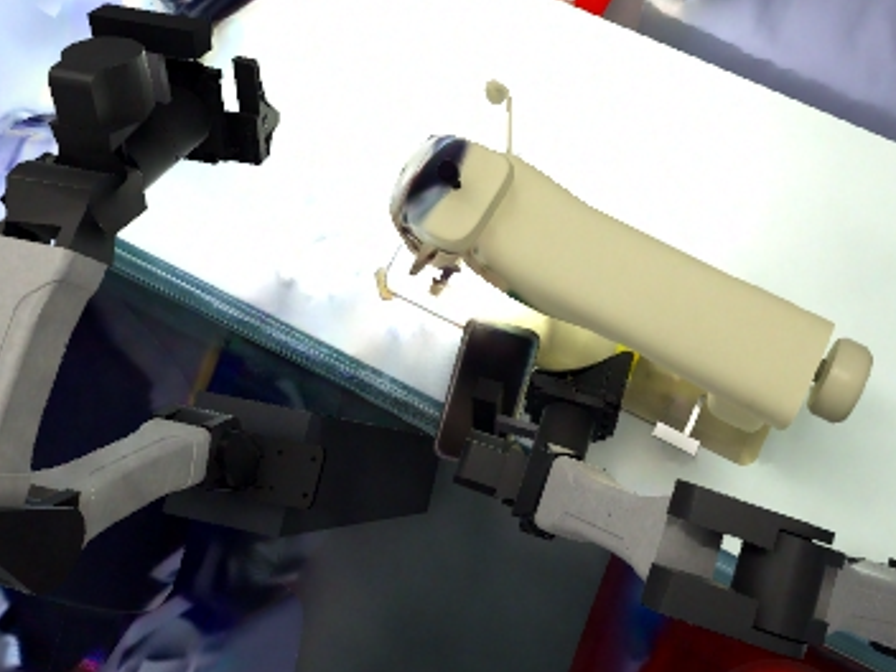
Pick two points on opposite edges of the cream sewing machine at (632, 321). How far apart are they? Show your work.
True span ≈ 43.8 cm
Endpoints: (407, 158), (781, 429)
Span in the image = sqrt((781 - 407)^2 + (429 - 158)^2) = 462 px
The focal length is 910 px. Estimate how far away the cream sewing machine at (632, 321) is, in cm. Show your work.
Distance = focal length * true span / span in the image = 910 * 43.8 / 462 = 86.3 cm
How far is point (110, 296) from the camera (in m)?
1.292
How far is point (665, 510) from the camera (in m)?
0.663
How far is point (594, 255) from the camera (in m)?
0.865
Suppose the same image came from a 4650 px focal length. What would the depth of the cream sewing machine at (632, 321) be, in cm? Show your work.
Distance = focal length * true span / span in the image = 4650 * 43.8 / 462 = 440.8 cm
